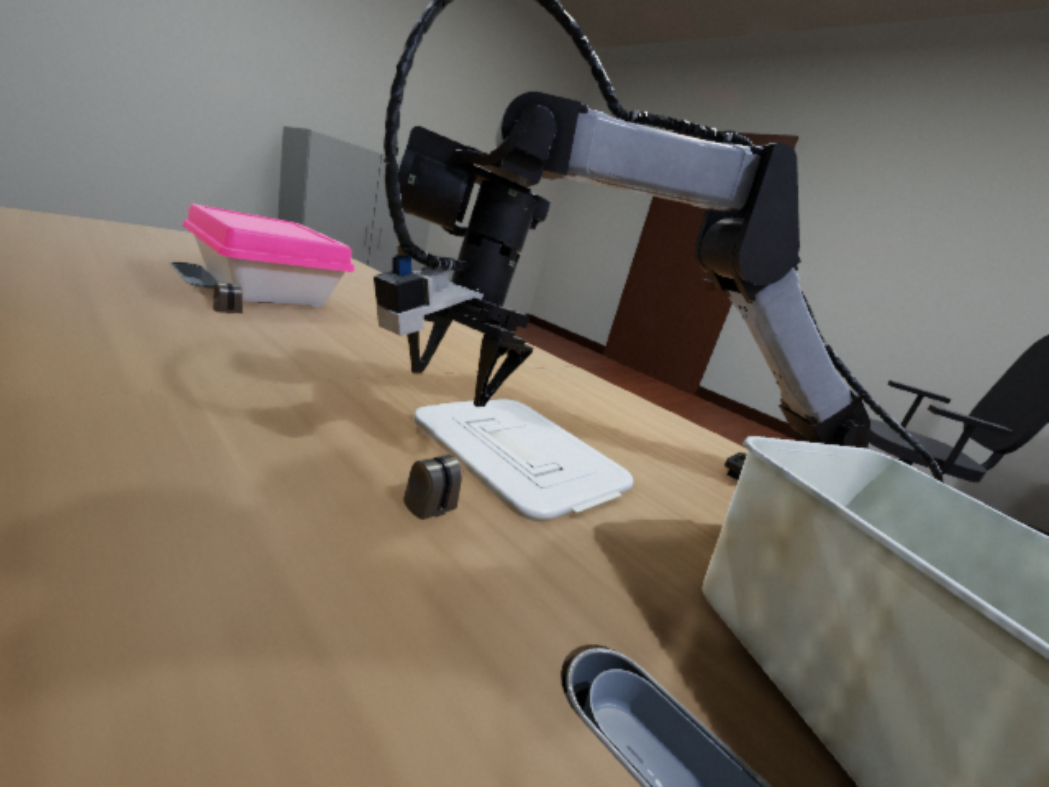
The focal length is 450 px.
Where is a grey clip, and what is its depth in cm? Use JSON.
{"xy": [430, 484], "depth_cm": 38.9}
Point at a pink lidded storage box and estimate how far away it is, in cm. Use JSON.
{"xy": [287, 279], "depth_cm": 88.6}
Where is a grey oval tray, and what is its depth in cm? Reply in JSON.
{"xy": [677, 736], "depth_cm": 28.6}
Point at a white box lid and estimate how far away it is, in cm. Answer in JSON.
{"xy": [531, 487], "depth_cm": 47.5}
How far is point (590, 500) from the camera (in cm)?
48.2
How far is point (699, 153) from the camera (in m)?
0.42
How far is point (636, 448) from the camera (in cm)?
67.0
